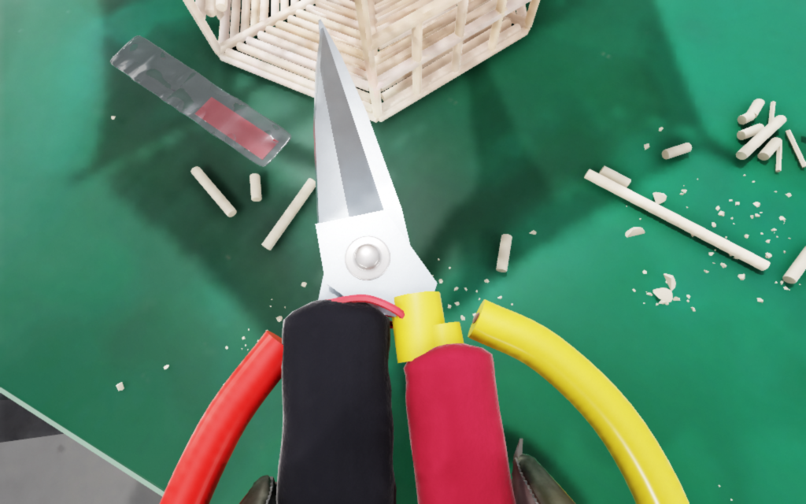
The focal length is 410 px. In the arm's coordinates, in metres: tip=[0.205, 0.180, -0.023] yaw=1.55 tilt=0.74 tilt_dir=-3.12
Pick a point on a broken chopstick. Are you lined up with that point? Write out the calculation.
Broken chopstick: at (211, 190)
Going straight down, the gripper lands at: (405, 443)
Error right in the image ~ -0.083 m
Error up in the image ~ 0.108 m
Image right, in the arm's axes = (cos(yaw), sin(yaw)) = (cos(1.55), sin(1.55)) = (0.021, 1.000)
Image up, in the arm's axes = (-sin(yaw), cos(yaw)) = (-1.000, 0.021)
Move = error right * image right + error up * image up = -0.083 * (0.021, 1.000) + 0.108 * (-1.000, 0.021) = (-0.110, -0.081) m
Goal = tip + move = (0.205, 0.180) + (-0.110, -0.081) = (0.095, 0.099) m
Distance to move = sqrt((-0.110)**2 + (-0.081)**2) = 0.137 m
Lined up (within 0.02 m)? 0.137 >= 0.02, so no
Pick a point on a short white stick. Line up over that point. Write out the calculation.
Short white stick: at (278, 229)
Going straight down, the gripper lands at: (405, 443)
Error right in the image ~ -0.052 m
Error up in the image ~ 0.087 m
Image right, in the arm's axes = (cos(yaw), sin(yaw)) = (cos(1.55), sin(1.55)) = (0.021, 1.000)
Image up, in the arm's axes = (-sin(yaw), cos(yaw)) = (-1.000, 0.021)
Move = error right * image right + error up * image up = -0.052 * (0.021, 1.000) + 0.087 * (-1.000, 0.021) = (-0.088, -0.050) m
Goal = tip + move = (0.205, 0.180) + (-0.088, -0.050) = (0.117, 0.130) m
Distance to move = sqrt((-0.088)**2 + (-0.050)**2) = 0.101 m
Lined up before moving (within 0.02 m)? 0.101 >= 0.02, so no
